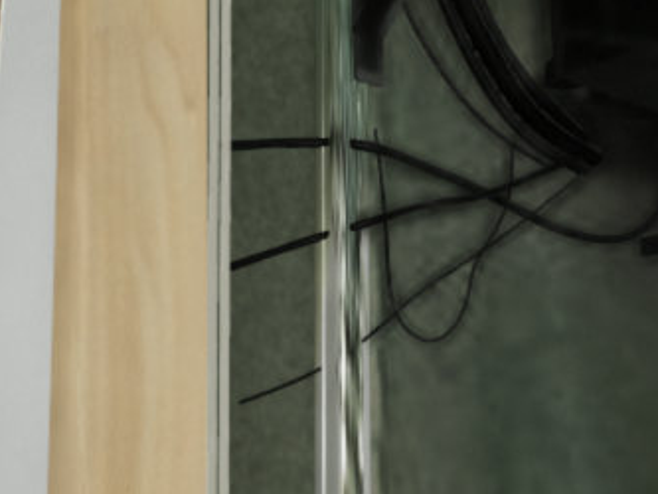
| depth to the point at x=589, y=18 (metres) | 1.63 |
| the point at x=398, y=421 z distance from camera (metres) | 1.44 |
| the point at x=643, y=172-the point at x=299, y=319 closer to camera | point at x=299, y=319 |
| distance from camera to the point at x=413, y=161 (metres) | 1.46 |
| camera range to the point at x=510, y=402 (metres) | 1.57 |
